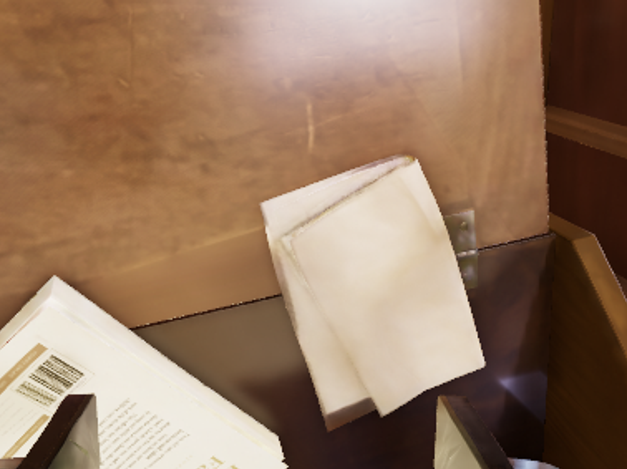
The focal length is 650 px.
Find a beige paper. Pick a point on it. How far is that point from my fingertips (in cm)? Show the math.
Where the fingertips would meet: pixel (268, 407), depth ≈ 17.7 cm
Beige paper: pixel (352, 317), depth ≈ 44.0 cm
Ahead = object depth − fingertip depth = 44.0 − 17.7 = 26.3 cm
Right of the fingertips ≈ 5.6 cm
Down from the fingertips ≈ 0.7 cm
Total distance = √(ahead² + right² + down²) = √(26.3² + 5.6² + 0.7²) = 26.9 cm
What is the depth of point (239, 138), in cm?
39.4
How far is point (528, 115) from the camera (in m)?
0.434
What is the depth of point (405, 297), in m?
0.441
